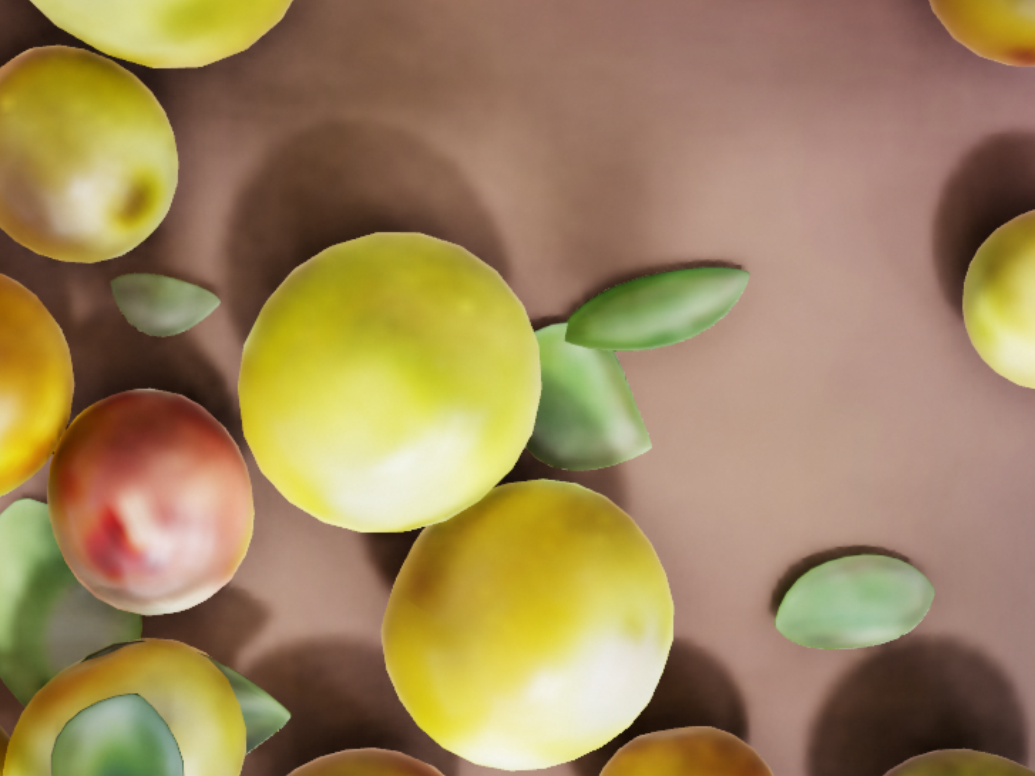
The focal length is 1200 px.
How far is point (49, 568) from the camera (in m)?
0.195
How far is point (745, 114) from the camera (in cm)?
18.8
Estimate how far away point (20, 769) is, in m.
0.172
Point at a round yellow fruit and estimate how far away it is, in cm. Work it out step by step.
Location: (508, 584)
Opposite edges: (401, 701), (656, 554)
Apparent size = √((656 − 401)² + (701 − 554)²) = 294 px
Real size ≈ 4.3 cm
Depth = focal length × real size / apparent size = 1200 × 4.3 / 294 = 17.6 cm
